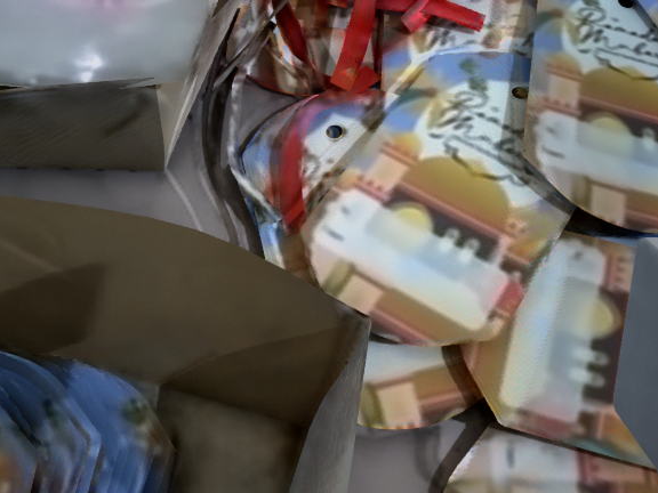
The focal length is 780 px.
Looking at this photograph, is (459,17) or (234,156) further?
(459,17)

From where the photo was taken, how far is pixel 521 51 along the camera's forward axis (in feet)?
0.794

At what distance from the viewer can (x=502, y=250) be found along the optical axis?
20.2 centimetres

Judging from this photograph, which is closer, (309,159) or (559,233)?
(559,233)

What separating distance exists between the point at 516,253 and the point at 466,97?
54mm

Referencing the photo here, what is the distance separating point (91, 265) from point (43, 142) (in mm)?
61

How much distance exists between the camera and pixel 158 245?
0.537 feet

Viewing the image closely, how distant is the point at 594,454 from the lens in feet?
0.603

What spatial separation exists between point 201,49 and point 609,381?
0.443 ft

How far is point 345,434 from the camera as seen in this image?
0.143 metres

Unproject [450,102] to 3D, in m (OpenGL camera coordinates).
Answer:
(0.035, 0.042, -0.228)

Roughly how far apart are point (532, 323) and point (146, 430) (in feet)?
0.315

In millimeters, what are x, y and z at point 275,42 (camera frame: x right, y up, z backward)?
(-17, 66, -252)

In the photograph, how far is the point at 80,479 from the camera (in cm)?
15.9

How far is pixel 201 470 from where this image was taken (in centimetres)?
18.7

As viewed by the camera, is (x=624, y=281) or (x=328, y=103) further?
(x=328, y=103)

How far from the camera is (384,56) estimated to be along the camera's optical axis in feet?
0.802
